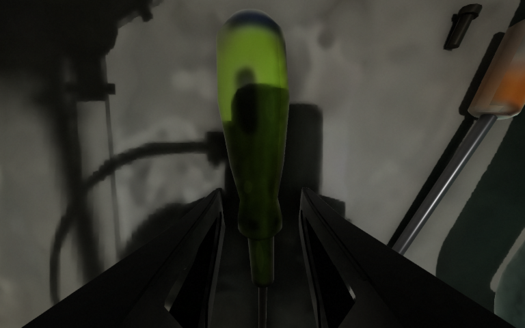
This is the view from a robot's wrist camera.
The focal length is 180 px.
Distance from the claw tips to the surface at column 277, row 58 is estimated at 6.9 centimetres.
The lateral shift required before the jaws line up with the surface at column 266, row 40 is 0.3 centimetres to the right.
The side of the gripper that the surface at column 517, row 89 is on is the right.
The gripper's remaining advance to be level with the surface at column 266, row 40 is 0.5 centimetres.
